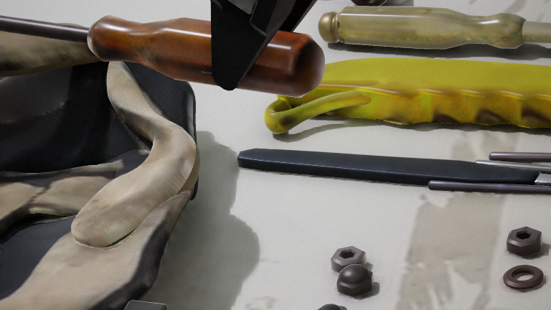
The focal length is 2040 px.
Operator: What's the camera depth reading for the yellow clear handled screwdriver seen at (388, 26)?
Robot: ~31.5 inches
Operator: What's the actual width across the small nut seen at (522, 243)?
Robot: ~0.5 inches
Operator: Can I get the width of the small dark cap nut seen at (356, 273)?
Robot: ~0.4 inches
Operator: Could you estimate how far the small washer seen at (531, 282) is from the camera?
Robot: ~25.5 inches
